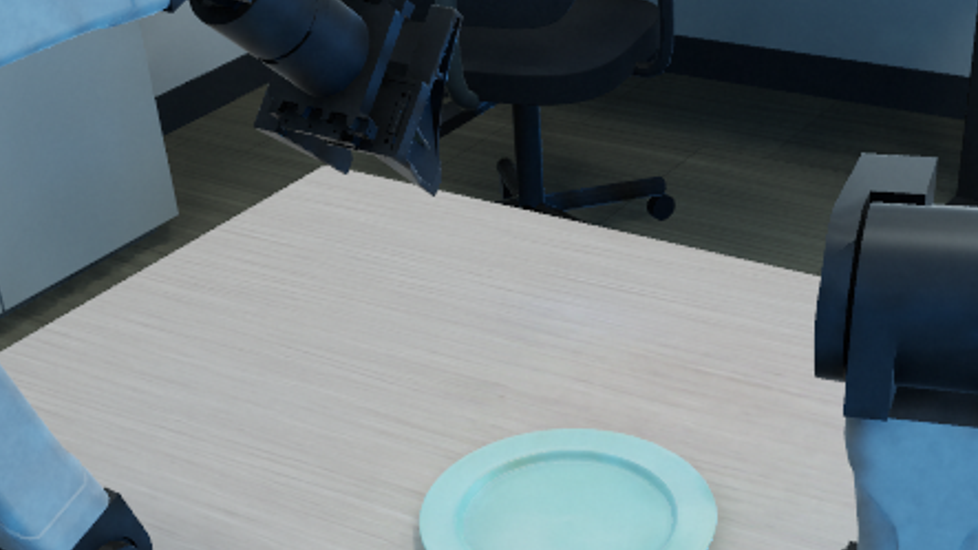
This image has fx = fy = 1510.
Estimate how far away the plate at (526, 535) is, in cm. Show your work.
Physical size ≈ 23.8 cm
Opposite edges: (420, 520), (716, 520)
Size in the image = 716 − 420 = 296 px
Distance = focal length × physical size ÷ size in the image = 1510 × 23.8 ÷ 296 = 121.4 cm
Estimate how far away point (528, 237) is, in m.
1.668
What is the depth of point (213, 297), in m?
1.614
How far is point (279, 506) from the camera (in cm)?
128.4
